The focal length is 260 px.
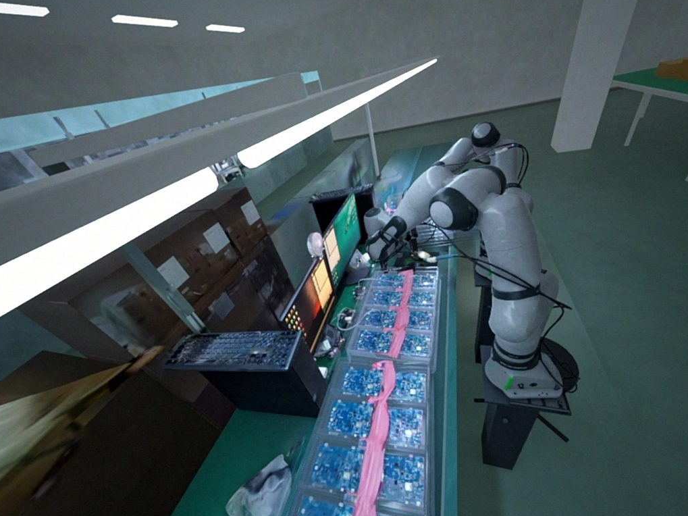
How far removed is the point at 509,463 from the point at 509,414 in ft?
1.638

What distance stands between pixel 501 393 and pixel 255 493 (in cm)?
84.7

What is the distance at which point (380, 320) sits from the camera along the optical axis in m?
1.161

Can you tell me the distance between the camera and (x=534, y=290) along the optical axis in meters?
0.576

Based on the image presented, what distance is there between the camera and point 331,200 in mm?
1735

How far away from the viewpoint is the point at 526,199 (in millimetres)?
1034

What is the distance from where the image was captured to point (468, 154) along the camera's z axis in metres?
1.258

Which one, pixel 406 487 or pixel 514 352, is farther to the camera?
pixel 514 352

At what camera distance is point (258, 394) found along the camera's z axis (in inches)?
34.85

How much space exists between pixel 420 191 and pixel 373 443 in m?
0.733

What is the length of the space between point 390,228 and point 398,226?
0.033 m

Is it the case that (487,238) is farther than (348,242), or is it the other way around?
(348,242)

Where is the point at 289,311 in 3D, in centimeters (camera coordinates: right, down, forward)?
(-18.6, 18.4, 88.0)

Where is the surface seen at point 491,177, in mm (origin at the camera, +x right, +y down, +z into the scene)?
(355, -194, 627)

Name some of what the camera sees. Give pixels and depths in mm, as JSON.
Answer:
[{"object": "crumpled sheet", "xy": [258, 496], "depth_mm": 727}, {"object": "monitor", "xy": [341, 251], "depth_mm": 1415}, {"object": "clear board tray", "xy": [377, 327], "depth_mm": 1095}, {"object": "black keyboard", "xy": [240, 350], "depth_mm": 777}]

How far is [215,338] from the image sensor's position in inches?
33.87

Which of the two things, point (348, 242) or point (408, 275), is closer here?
point (408, 275)

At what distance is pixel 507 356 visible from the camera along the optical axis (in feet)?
2.380
